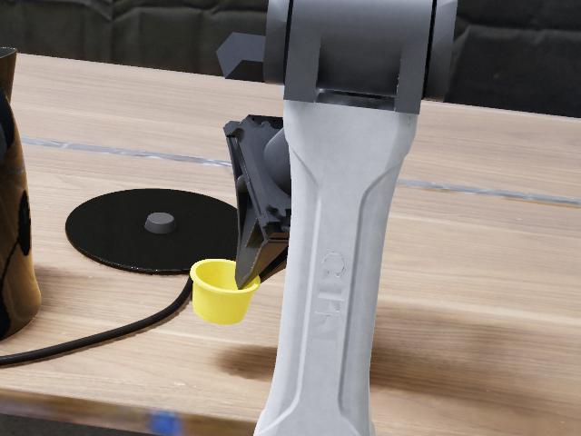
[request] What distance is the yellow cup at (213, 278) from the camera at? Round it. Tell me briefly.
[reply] Roughly 112 cm from the viewpoint.
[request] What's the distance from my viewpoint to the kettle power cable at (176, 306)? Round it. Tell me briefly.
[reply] 119 cm.
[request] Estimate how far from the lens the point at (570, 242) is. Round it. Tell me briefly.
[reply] Maybe 138 cm.
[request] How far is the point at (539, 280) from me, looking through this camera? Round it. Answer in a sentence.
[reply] The point at (539, 280) sits about 130 cm away.
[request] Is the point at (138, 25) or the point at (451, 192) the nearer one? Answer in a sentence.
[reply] The point at (451, 192) is closer to the camera.
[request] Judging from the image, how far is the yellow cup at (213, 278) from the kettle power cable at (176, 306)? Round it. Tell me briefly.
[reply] Roughly 8 cm in a straight line.
